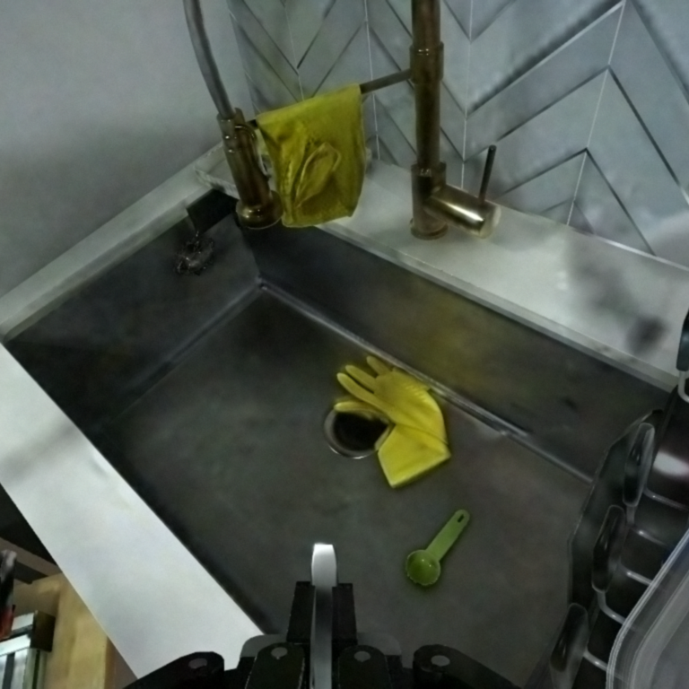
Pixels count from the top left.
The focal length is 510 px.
The Euclidean distance from the gripper fingertips to the faucet spout located at (254, 180) is 43 centimeters.
